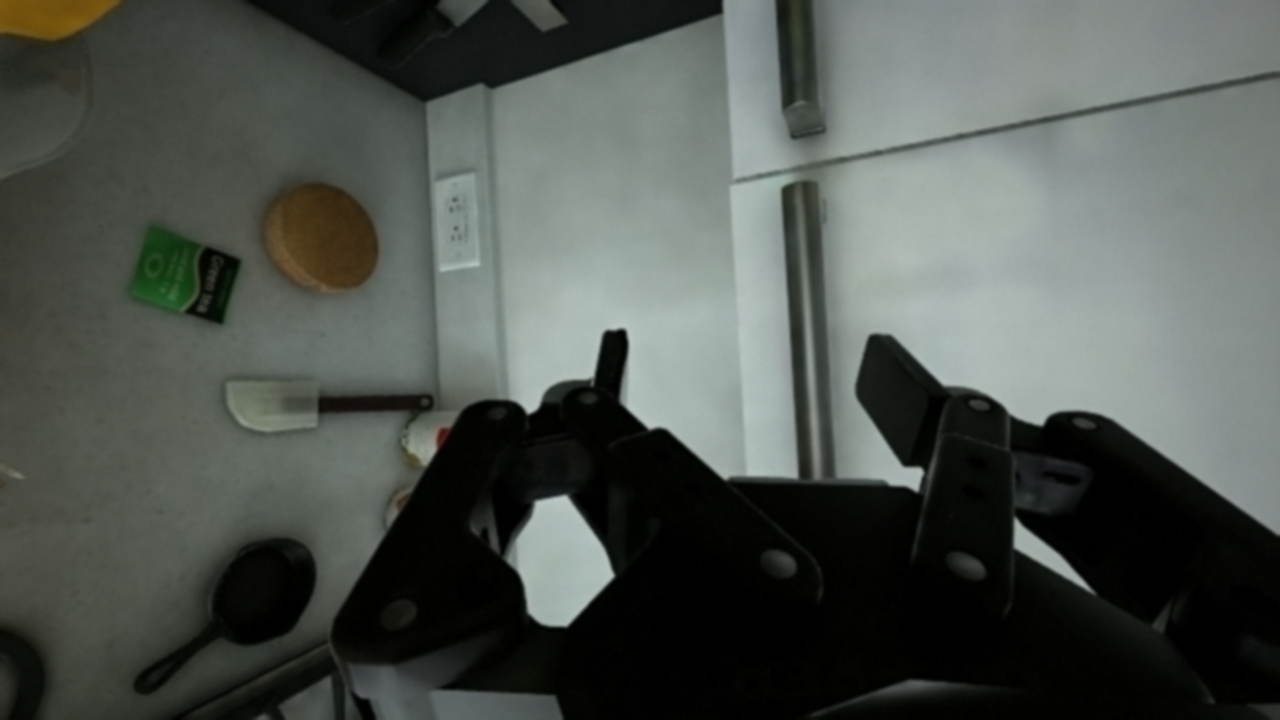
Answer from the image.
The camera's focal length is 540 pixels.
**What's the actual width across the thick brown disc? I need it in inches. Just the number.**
4.5

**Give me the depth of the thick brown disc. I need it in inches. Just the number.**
23.4

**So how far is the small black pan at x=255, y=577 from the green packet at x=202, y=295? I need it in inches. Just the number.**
10.7

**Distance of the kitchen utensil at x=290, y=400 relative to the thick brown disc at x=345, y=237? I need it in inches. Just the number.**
7.3

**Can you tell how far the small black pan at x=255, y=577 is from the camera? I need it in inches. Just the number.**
20.3

